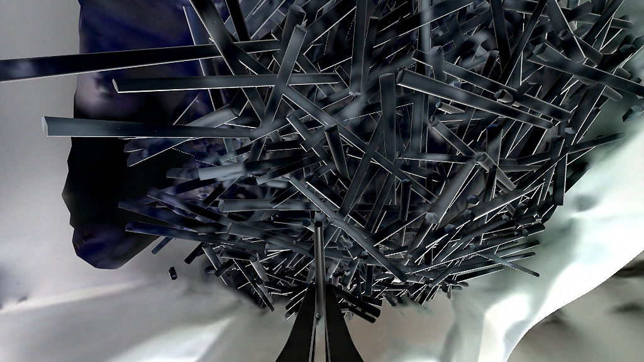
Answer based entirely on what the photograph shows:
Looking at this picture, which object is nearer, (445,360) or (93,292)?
(93,292)

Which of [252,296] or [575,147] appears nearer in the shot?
[575,147]

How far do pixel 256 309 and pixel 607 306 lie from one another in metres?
0.528

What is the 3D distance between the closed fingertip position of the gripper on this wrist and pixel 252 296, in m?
0.083

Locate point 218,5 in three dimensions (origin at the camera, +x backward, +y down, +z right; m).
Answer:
(-0.087, -0.066, -0.039)

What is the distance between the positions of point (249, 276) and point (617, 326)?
56.2 centimetres

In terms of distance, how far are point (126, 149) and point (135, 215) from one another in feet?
0.119

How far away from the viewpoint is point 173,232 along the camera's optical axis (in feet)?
0.347

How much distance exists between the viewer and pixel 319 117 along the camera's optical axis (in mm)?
81

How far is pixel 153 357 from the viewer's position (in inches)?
4.61

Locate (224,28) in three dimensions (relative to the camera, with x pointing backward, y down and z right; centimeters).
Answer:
(-6.1, -4.0, -2.5)

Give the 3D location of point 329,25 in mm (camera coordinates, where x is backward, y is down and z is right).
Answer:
(-77, -52, 3)

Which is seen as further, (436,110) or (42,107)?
(436,110)

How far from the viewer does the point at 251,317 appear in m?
0.164

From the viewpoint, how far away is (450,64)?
87mm

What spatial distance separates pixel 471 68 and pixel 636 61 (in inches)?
3.14

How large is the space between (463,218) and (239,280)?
14.7cm

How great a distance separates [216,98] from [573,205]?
0.665 ft

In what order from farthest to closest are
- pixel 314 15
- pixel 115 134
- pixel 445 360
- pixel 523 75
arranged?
pixel 445 360 > pixel 523 75 > pixel 314 15 > pixel 115 134

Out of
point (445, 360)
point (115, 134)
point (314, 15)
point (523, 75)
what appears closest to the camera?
point (115, 134)

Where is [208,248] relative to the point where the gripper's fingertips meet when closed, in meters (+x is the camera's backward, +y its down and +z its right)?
(-0.021, -0.015, -0.063)

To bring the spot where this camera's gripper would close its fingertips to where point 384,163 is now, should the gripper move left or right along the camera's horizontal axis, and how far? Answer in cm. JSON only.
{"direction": "right", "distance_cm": 2.5}

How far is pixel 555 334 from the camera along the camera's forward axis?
46.8cm

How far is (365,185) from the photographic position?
0.101 meters

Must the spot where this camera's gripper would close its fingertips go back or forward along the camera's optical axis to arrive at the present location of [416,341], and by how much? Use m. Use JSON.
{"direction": "forward", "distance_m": 0.038}

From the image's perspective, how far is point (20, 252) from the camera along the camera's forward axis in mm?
68

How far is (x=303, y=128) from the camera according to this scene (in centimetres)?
8.5
